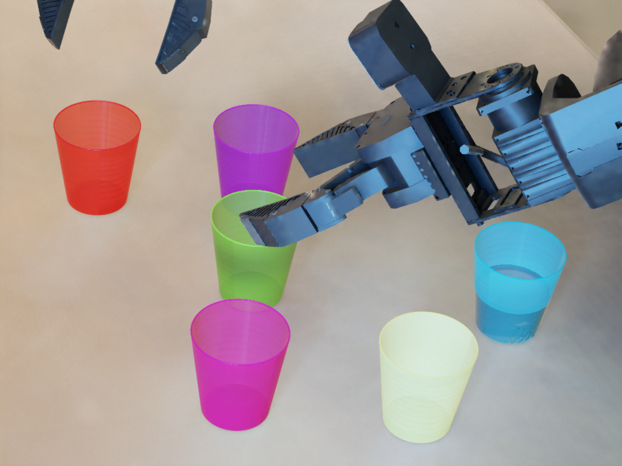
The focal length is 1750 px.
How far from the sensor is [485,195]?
1.298m

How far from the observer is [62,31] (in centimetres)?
153.8

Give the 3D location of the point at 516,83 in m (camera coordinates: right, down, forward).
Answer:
(0.142, -0.104, 1.208)

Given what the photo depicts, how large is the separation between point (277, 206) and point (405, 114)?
0.389 feet

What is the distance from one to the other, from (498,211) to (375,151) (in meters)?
0.099

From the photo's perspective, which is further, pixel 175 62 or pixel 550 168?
pixel 175 62

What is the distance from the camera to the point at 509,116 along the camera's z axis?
3.981 ft

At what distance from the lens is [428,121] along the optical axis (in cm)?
125.0

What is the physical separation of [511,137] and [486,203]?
0.281 ft

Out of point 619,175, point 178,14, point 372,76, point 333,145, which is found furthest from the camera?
point 178,14

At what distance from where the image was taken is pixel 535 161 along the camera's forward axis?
1224 mm

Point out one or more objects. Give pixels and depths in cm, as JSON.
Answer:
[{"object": "blue plastic cup", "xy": [517, 300], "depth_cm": 143.0}, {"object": "pink plastic cup", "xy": [254, 337], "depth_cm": 138.1}, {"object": "red plastic cup", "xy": [104, 178], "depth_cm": 153.2}, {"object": "yellow plastic cup", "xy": [409, 352], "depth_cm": 138.9}]

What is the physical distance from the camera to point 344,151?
1.396 m

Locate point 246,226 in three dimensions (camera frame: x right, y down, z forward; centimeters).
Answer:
(-4.9, -0.5, 133.9)

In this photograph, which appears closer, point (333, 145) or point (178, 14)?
point (333, 145)

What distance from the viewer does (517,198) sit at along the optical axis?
126.5 cm

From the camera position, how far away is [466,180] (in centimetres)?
128.9

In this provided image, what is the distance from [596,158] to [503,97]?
87 millimetres
